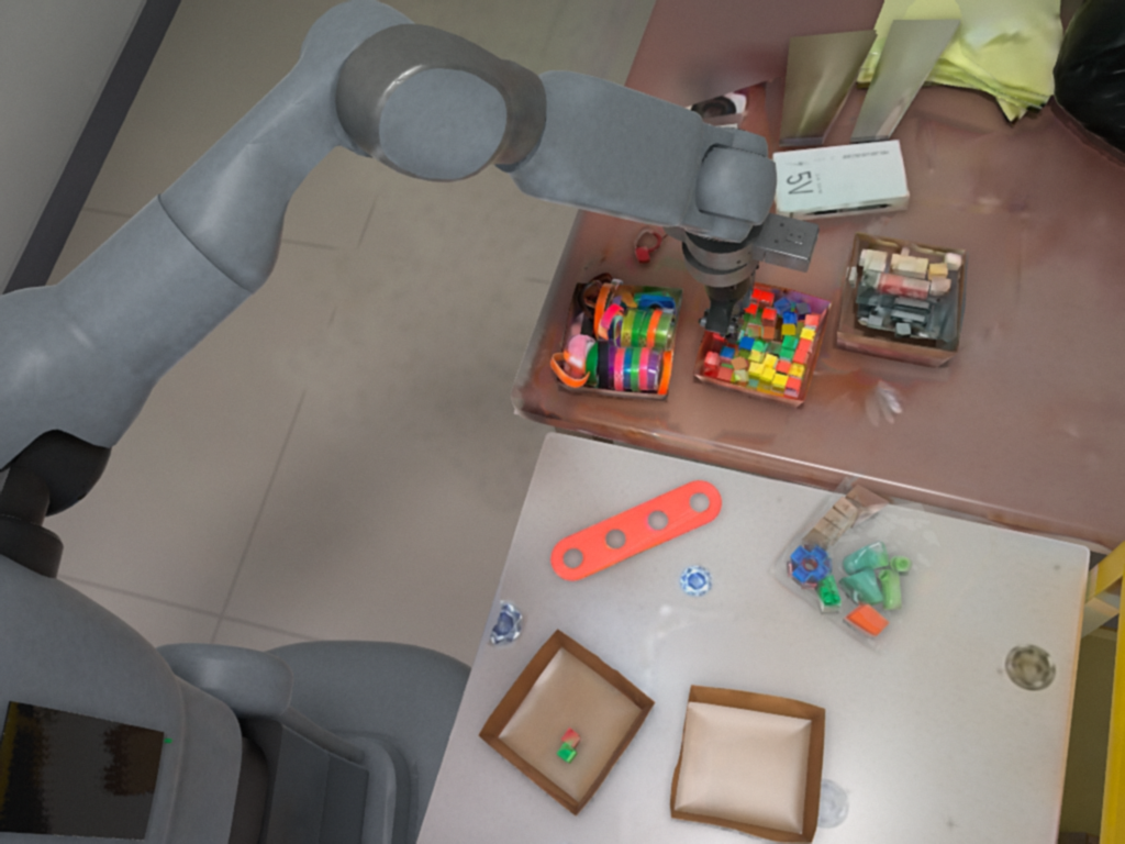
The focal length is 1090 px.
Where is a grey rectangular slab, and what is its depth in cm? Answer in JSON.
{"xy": [913, 47], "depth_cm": 136.5}
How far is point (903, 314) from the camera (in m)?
1.20
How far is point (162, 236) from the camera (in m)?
0.69
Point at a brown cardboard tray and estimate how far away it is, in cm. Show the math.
Location: (550, 704)
Edges: (526, 775), (608, 665)
Apparent span = sqrt((608 - 526)**2 + (775 - 665)**2) = 137 px
Real span ~ 13.9 cm
Distance = focal length * real span / apparent span = 1090 * 13.9 / 137 = 110.6 cm
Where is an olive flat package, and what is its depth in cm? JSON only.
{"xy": [820, 69], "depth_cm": 138.6}
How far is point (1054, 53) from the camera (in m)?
1.32
